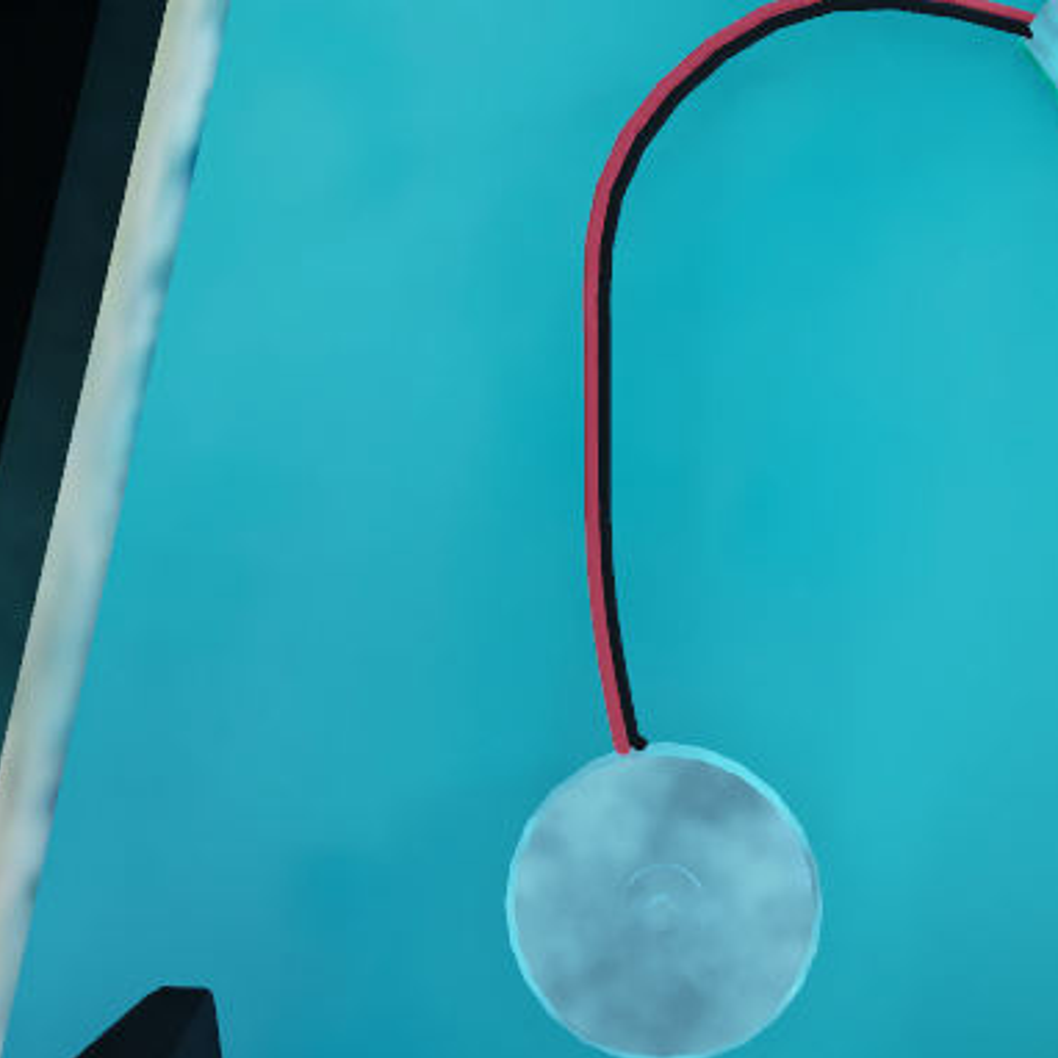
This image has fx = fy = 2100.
The silver motor located at (643, 854): how wide?
24 mm
Compute the depth of the silver motor located at (643, 854) in camera coordinates.
158 mm
